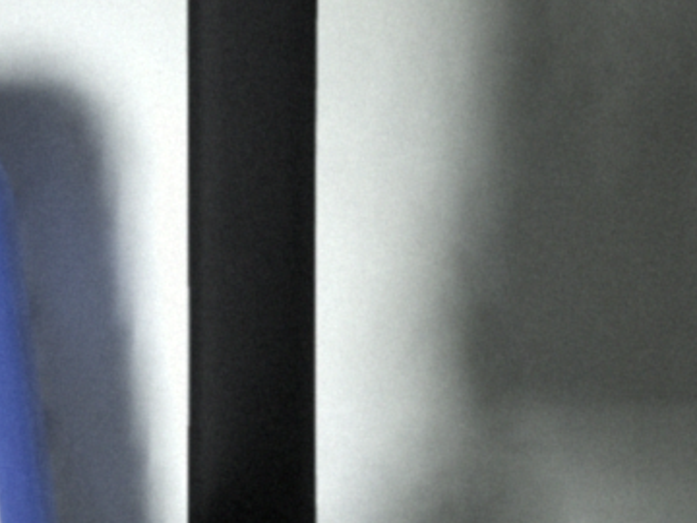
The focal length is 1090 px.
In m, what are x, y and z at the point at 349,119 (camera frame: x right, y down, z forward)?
(0.000, -0.026, 0.201)

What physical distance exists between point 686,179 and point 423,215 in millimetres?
47

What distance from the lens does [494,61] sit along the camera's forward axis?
201 mm

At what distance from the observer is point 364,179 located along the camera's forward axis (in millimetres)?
202

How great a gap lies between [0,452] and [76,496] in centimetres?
5.2

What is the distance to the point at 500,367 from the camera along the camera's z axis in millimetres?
203

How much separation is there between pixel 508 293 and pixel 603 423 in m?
0.030

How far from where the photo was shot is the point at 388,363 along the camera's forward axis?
0.667 ft

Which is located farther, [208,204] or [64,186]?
[64,186]

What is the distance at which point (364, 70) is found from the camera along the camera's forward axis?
20.1 cm

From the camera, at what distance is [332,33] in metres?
0.200

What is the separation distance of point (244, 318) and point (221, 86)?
0.018m

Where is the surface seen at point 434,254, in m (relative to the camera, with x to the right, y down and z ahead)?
(0.016, -0.001, 0.202)

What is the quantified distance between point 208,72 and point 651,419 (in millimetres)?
144

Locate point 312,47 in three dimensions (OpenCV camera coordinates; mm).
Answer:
(-3, -16, 84)

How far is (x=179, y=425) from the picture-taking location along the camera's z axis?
204 mm

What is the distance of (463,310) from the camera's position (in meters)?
0.203

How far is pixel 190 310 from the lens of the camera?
8.8 cm

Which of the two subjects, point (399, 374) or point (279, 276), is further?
point (399, 374)

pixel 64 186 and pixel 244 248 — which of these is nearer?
pixel 244 248

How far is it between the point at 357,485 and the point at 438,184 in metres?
0.058
